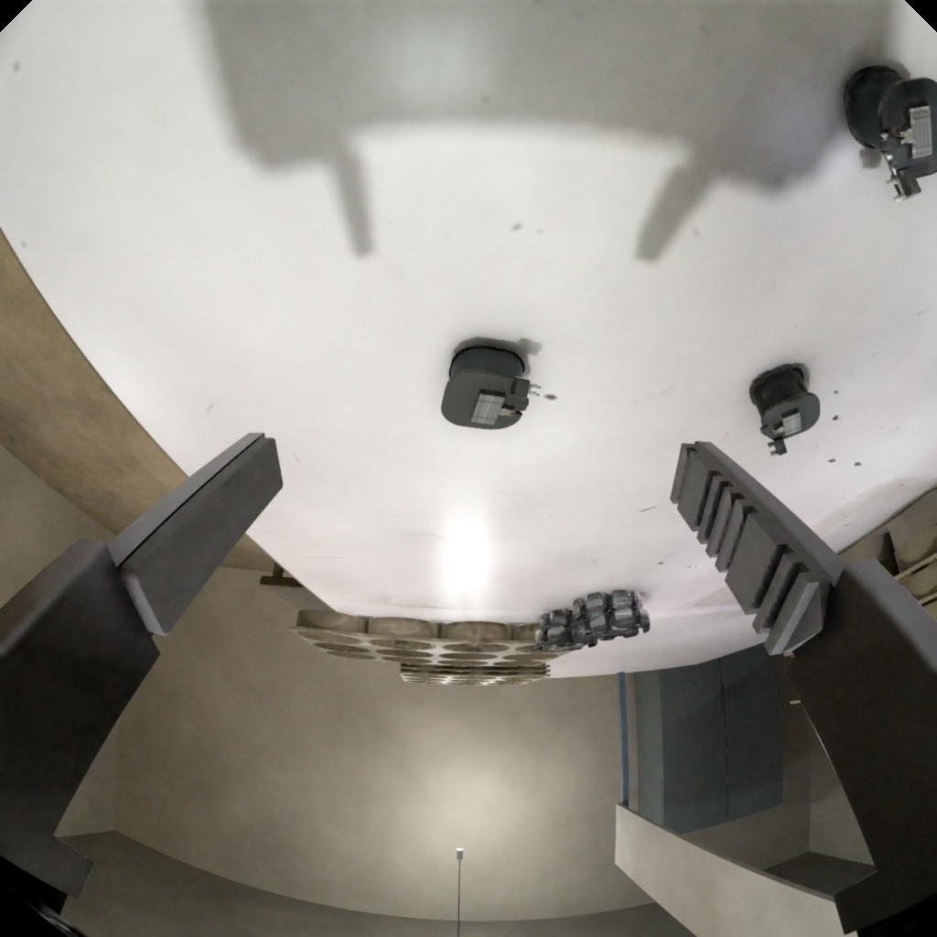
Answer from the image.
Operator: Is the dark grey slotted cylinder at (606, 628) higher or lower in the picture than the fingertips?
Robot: In the picture, the dark grey slotted cylinder at (606, 628) appears lower than the fingertips.
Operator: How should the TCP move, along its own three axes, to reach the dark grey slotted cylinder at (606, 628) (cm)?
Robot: The gripper should go 14.1 cm to the right, 31.9 cm down and 26.7 cm forward.
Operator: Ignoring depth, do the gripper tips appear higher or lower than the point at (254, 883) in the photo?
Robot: The gripper tips are higher in the photo.
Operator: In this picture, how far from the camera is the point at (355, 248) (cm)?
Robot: About 13.0 cm.
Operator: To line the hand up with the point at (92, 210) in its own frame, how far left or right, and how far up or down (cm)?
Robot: The alignment correction needed for the point at (92, 210) in the gripper frame is 14.1 cm to the left and 7.7 cm up.
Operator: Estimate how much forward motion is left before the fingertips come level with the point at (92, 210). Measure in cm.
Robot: 5.0 cm from the fingertips.
